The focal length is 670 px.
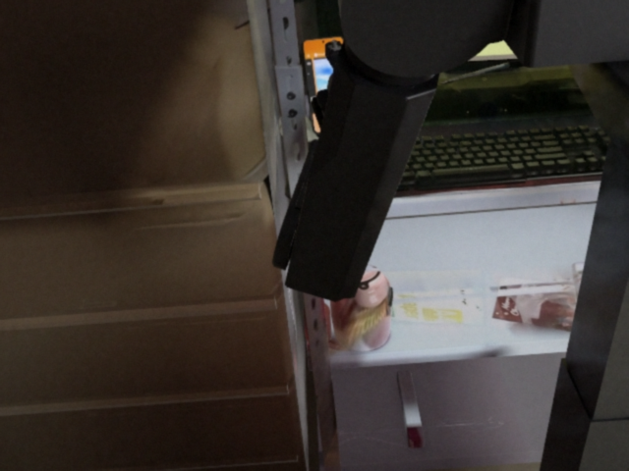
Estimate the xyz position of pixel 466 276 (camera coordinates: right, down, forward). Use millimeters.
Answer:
(323, 87, 1435)

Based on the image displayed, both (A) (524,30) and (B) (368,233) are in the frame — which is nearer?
(A) (524,30)

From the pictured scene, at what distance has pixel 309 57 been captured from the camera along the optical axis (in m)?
1.231

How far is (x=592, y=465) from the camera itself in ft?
1.995

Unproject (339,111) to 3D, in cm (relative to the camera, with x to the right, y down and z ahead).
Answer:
(2.1, -10.5, 57.1)

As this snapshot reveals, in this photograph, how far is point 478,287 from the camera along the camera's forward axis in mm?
1401

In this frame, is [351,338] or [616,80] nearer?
[616,80]

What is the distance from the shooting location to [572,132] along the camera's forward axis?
1.159m

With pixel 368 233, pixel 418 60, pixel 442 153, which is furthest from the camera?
pixel 442 153

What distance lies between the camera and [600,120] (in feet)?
1.592

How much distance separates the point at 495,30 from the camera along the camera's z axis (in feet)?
1.612

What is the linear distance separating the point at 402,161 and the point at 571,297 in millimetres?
886

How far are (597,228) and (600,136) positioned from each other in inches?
26.69

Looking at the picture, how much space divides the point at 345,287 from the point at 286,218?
0.340ft

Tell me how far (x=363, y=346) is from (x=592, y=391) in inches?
28.14

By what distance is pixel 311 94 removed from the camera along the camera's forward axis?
1240 millimetres

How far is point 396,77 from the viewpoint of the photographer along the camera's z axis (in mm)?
529
